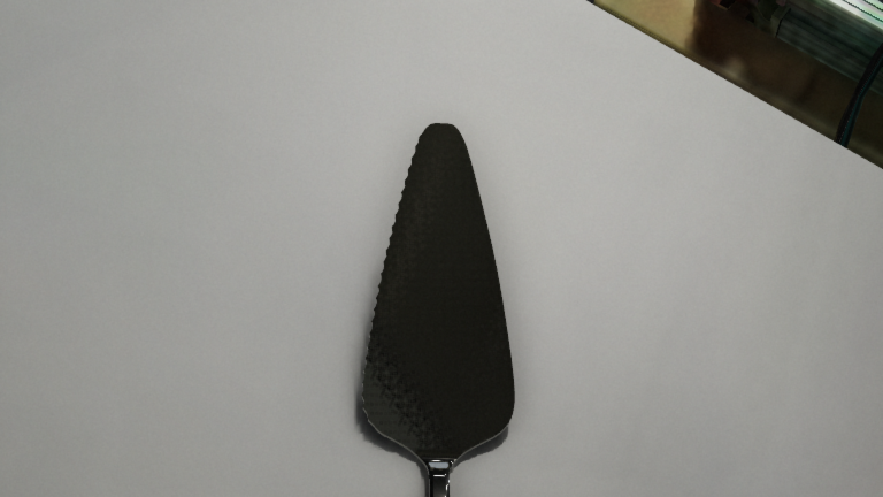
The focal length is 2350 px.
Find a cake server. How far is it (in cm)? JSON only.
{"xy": [435, 411], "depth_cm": 72.4}
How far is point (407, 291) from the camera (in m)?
0.74
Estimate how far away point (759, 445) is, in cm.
73.1
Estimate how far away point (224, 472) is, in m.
0.71
